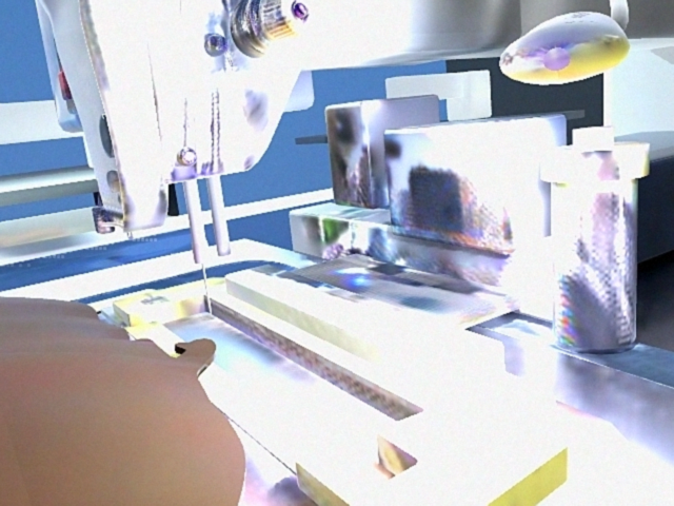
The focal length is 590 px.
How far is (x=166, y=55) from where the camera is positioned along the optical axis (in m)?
0.23

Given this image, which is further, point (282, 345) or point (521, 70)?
point (282, 345)

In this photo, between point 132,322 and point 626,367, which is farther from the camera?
point 132,322

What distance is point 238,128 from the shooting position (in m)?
0.26

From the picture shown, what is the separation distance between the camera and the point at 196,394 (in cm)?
21.7

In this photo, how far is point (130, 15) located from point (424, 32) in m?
0.14

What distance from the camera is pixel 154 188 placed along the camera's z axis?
246mm

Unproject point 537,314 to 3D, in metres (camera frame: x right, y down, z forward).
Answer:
(0.098, 0.030, 0.289)

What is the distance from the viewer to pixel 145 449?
0.526 feet

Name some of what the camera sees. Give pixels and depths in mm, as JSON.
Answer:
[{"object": "machine lamp", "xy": [585, 33], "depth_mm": 106}]

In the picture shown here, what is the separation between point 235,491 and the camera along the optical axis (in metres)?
0.16

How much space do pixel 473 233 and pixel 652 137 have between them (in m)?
0.29

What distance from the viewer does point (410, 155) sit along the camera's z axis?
1.094ft

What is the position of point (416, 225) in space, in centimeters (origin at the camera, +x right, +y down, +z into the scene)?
(4.6, -1.6, 34.2)

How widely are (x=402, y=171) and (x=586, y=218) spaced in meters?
0.12

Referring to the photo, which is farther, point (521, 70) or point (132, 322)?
point (132, 322)

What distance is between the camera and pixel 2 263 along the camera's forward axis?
63.0cm

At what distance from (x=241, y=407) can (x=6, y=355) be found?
87 mm
